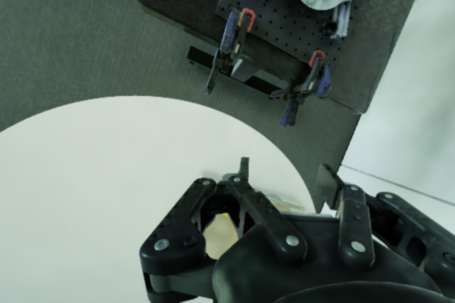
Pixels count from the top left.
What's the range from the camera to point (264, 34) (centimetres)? 42.1
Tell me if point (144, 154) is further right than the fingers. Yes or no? No
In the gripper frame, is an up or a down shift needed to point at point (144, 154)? down
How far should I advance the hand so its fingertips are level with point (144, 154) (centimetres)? 27.1
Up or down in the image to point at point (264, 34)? up
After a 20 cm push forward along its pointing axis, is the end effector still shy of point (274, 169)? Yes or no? Yes
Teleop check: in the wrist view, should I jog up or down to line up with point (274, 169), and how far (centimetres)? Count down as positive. 17.6
